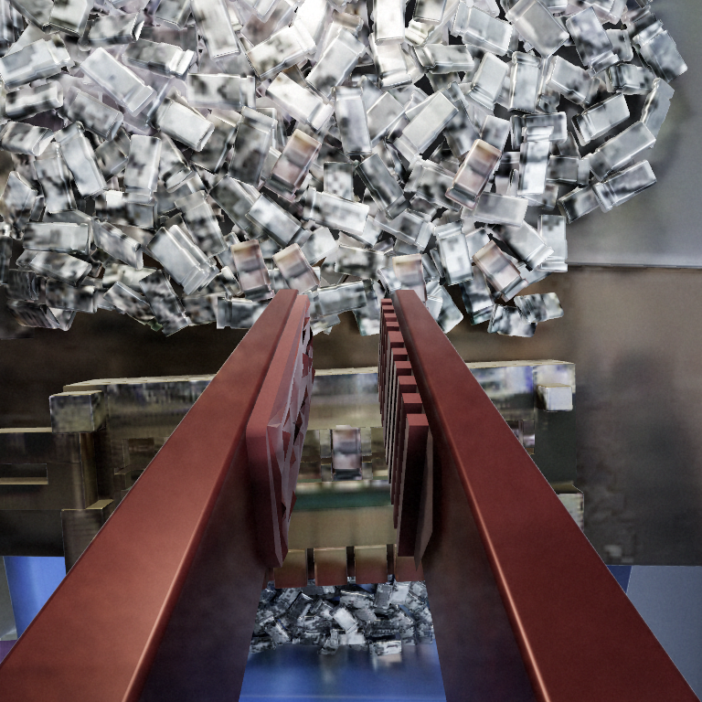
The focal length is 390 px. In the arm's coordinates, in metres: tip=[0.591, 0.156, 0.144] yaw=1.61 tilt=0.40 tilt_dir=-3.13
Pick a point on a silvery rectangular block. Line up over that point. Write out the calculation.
Silvery rectangular block: pixel (596, 50)
Where the gripper would land: (345, 337)
Gap right in the picture ~ 0.069 m
Gap up in the picture ~ 0.081 m
Picture right, in the arm's axes = (cos(yaw), sin(yaw)) = (cos(1.61), sin(1.61)) = (-0.039, 0.999)
Picture up, in the arm's axes = (-sin(yaw), cos(yaw)) = (-0.999, -0.039)
Move = gap right * picture right + gap up * picture up = 0.069 * (-0.039, 0.999) + 0.081 * (-0.999, -0.039) = (-0.084, 0.066) m
Goal = tip + move = (0.591, 0.156) + (-0.084, 0.066) = (0.507, 0.222) m
Distance to move = sqrt((-0.084)**2 + 0.066**2) = 0.107 m
Lined up already (within 0.02 m)? 0.107 >= 0.02, so no
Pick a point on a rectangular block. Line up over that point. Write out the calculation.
Rectangular block: pixel (281, 176)
Where the gripper would land: (345, 337)
Gap right in the picture ~ -0.017 m
Gap up in the picture ~ 0.043 m
Picture right, in the arm's axes = (cos(yaw), sin(yaw)) = (cos(1.61), sin(1.61)) = (-0.039, 0.999)
Picture up, in the arm's axes = (-sin(yaw), cos(yaw)) = (-0.999, -0.039)
Move = gap right * picture right + gap up * picture up = -0.017 * (-0.039, 0.999) + 0.043 * (-0.999, -0.039) = (-0.042, -0.019) m
Goal = tip + move = (0.591, 0.156) + (-0.042, -0.019) = (0.549, 0.137) m
Distance to move = sqrt((-0.042)**2 + (-0.019)**2) = 0.046 m
Lined up already (within 0.02 m)? 0.046 >= 0.02, so no
